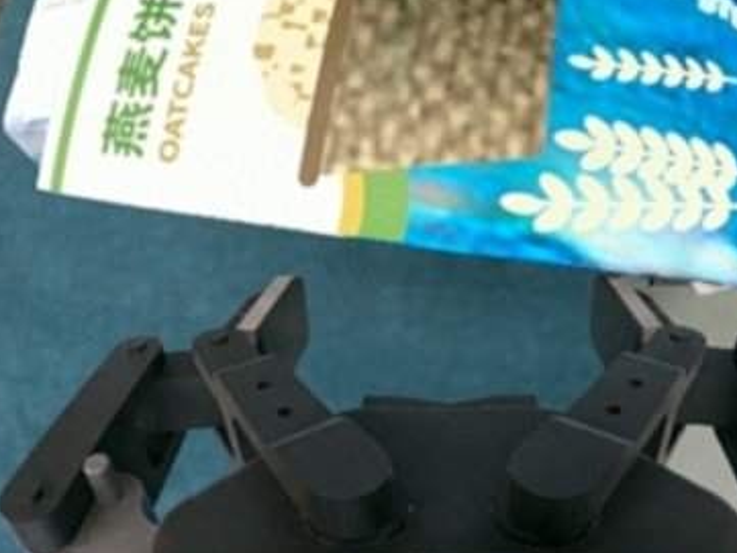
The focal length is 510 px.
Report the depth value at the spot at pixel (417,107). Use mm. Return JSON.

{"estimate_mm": 122}

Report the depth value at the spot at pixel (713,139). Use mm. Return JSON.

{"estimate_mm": 120}

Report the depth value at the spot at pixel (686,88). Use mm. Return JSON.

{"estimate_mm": 119}

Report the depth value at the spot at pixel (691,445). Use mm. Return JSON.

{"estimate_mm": 1159}

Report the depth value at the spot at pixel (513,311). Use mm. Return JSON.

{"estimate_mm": 442}

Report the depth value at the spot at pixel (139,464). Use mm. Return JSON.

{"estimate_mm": 91}

